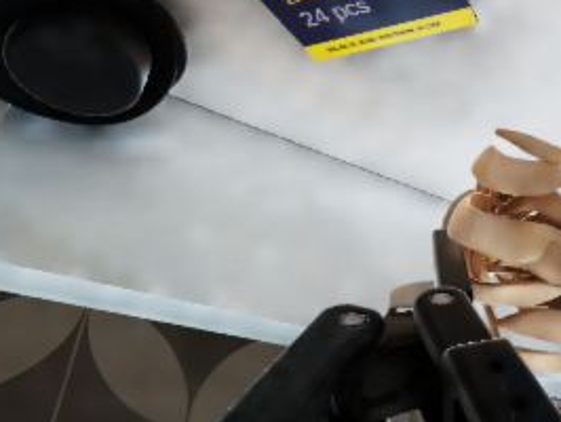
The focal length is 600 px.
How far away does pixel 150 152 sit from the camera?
19.1cm

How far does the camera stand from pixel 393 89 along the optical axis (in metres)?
0.189

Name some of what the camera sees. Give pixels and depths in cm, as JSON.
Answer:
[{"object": "tan hair clip", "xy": [479, 222], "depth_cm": 14.1}]

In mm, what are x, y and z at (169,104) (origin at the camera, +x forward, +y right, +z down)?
(202, -32, -34)

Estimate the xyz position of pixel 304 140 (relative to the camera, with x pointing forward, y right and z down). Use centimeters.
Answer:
(21.5, 1.0, -2.5)

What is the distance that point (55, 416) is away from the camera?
591 mm

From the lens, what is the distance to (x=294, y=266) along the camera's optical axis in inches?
7.55

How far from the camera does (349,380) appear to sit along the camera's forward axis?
11.8cm

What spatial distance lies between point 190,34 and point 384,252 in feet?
0.308

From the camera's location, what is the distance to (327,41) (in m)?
0.171

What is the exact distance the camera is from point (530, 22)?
160 mm

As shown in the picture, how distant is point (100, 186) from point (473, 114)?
115 mm

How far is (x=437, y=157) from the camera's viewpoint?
0.215 m
